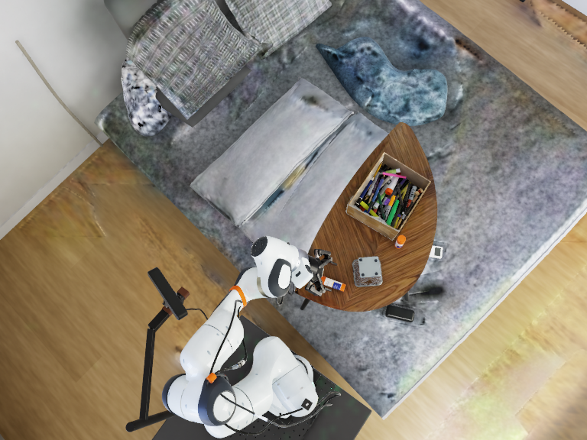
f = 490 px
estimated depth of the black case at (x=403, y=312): 2.2 m.
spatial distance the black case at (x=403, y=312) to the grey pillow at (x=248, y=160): 1.0 m.
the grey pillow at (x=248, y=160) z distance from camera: 2.3 m.
